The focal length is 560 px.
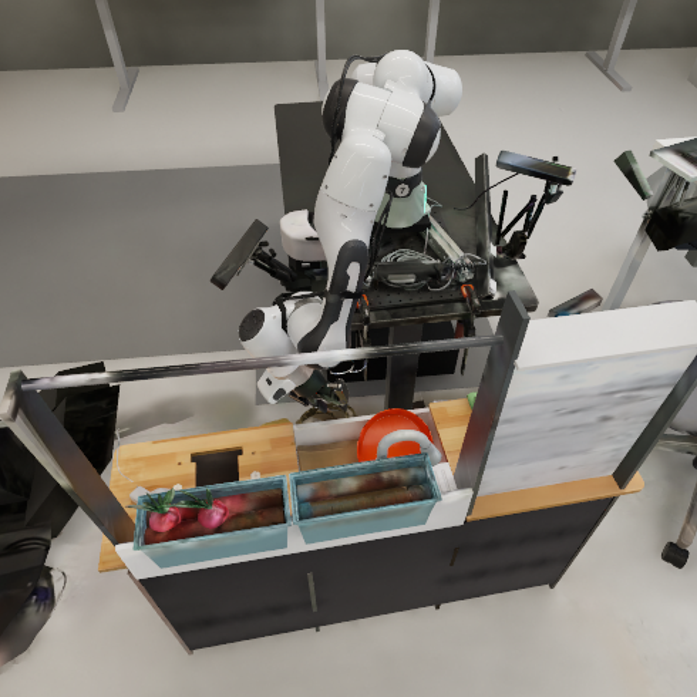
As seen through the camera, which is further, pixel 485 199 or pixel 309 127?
pixel 309 127

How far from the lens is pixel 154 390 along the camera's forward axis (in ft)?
6.868

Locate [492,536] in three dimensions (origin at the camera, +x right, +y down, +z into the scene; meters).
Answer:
(0.325, 0.423, 1.255)

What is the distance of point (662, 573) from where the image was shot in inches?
64.45

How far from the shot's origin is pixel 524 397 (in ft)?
2.999

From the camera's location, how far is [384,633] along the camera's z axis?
152.9 cm

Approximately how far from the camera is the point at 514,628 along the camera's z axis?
5.047 feet

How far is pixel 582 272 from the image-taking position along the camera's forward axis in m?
2.559

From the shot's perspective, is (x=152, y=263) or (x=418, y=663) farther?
(x=152, y=263)

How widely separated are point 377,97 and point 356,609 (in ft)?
3.973

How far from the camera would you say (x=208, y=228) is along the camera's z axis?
9.105ft

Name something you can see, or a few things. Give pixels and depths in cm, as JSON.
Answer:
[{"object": "radish", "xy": [208, 512], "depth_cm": 96.5}, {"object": "teal planter", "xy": [315, 495], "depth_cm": 101.1}, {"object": "gray faucet", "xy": [401, 435], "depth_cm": 101.7}]

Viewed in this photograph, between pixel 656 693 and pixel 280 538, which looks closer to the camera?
pixel 280 538

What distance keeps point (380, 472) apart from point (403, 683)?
0.761 meters

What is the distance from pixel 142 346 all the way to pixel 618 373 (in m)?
1.835

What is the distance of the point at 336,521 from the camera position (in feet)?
3.251

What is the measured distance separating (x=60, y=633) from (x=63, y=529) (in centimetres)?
30.9

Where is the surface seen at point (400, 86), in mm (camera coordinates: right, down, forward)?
(93, -469, 994)
